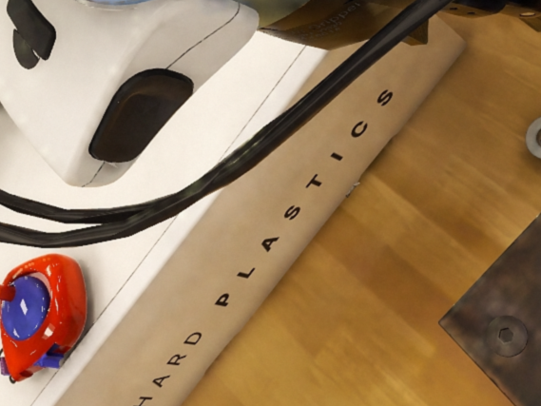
[request] distance from camera to the spot at pixel (9, 403) in cm? Format: JSON
[reply] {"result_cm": 50.7}
[request] Which lies at a shorter distance from the camera: the spot at pixel (281, 9) or the spot at pixel (363, 90)? Format: JSON
[reply] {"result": "spot at pixel (281, 9)"}
[request] Measure how much further back the spot at pixel (145, 298) is relative to the spot at pixel (64, 27). Measure in cm. Format: JSON
[reply] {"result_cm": 26.9}
[request] Please tell me the depth of the spot at pixel (188, 352) as seen from the camera. Measure in cm. Format: JSON
[reply] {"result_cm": 54.4}
[request] Estimate the distance that separates the spot at pixel (188, 352) and the spot at pixel (145, 298). Measure in cm. Format: JSON
[reply] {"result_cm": 7.9}
[request] At what distance from the camera does the spot at pixel (431, 46) appear in cm? Format: JSON
[reply] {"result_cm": 49.6}
[request] Measure the spot at pixel (9, 403) to the spot at pixel (281, 9), straight line. Measure in cm. Format: JSON
[reply] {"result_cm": 37.1}
